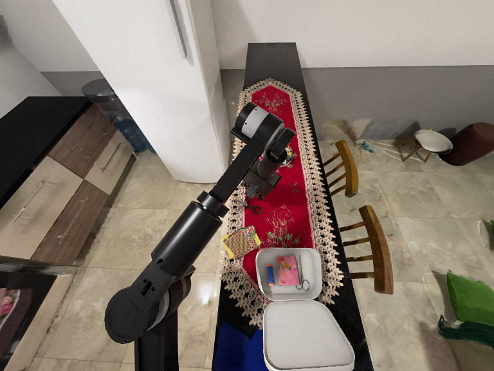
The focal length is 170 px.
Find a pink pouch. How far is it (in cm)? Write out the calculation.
Pixel: (290, 272)
Edge pixels: (277, 271), (297, 269)
Apparent size = √((297 − 277)² + (271 − 269)²) = 20 px
Actual size ≈ 6.1 cm
Depth = focal length × actual size / apparent size = 170 × 6.1 / 20 = 51.9 cm
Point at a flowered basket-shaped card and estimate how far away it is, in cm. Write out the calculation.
Pixel: (247, 242)
Edge pixels: (230, 249), (255, 233)
Apparent size = √((255 − 230)² + (249 − 233)²) = 30 px
Actual size ≈ 10.2 cm
Depth = focal length × actual size / apparent size = 170 × 10.2 / 30 = 57.8 cm
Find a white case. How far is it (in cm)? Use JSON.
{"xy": [301, 346], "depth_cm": 37.4}
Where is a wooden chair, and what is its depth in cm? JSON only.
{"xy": [352, 188], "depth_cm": 85.1}
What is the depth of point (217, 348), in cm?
43.5
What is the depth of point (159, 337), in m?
0.29
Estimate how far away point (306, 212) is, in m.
0.63
